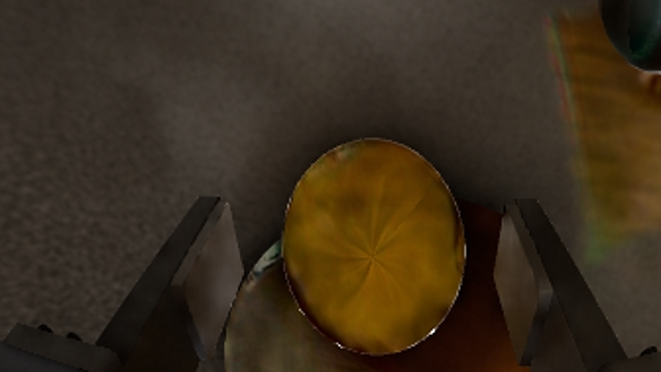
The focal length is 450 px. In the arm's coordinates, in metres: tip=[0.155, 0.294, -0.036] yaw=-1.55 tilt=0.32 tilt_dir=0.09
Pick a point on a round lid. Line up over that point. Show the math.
Round lid: pixel (396, 262)
Spot straight below the gripper: (369, 224)
Gap right in the picture ≈ 0.009 m
Gap up in the picture ≈ -0.013 m
Picture right, in the arm's axes = (cos(yaw), sin(yaw)) = (cos(-1.55), sin(-1.55)) = (0.021, -1.000)
Picture up, in the arm's axes = (-sin(yaw), cos(yaw)) = (1.000, 0.021)
Move = gap right * picture right + gap up * picture up = 0.009 * (0.021, -1.000) + (-0.013) * (1.000, 0.021) = (-0.013, -0.009) m
New position = tip + move = (0.155, 0.294) + (-0.013, -0.009) = (0.142, 0.285) m
Distance to move = sqrt((-0.013)^2 + (-0.009)^2) = 0.016 m
Lined up before the move (within 0.02 m)? 0.016 < 0.02, so yes
